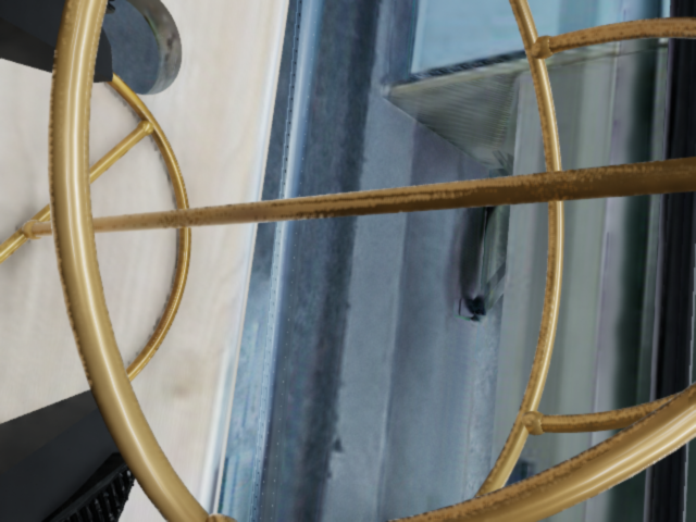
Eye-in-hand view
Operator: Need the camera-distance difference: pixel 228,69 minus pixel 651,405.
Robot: Approx. 18.2 cm
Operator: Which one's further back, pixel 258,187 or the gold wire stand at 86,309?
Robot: Pixel 258,187
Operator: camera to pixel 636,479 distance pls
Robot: Approx. 108.3 cm
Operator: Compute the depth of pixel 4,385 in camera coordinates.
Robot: Approx. 24.2 cm
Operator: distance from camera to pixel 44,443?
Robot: Approx. 13.0 cm
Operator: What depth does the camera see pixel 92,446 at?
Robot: Approx. 15.2 cm
